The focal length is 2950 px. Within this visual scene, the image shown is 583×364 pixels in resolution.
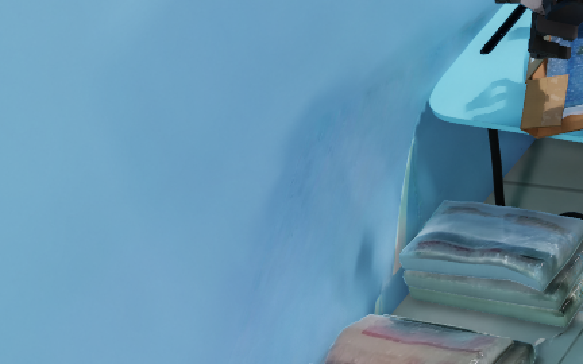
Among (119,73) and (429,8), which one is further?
(429,8)

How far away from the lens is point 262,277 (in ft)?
14.608

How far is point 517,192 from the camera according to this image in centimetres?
484.8

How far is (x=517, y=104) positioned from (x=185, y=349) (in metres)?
0.672

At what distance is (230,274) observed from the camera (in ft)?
14.418

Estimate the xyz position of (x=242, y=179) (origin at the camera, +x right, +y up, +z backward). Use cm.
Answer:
(-7.3, 0.3, -438.7)

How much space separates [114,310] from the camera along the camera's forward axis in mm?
4211

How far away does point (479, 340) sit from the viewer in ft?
14.694

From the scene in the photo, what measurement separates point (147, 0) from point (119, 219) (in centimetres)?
31.3

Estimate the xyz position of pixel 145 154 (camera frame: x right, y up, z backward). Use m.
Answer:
(-0.209, 0.040, -4.217)

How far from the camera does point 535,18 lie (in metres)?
4.490

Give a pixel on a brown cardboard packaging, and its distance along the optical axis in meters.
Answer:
(540,100), 4.533 meters

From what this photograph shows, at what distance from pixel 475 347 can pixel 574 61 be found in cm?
48.6

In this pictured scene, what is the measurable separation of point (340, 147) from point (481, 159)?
1.206ft

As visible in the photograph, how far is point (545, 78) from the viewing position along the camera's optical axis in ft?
15.002

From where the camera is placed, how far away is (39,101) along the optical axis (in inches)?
159.10
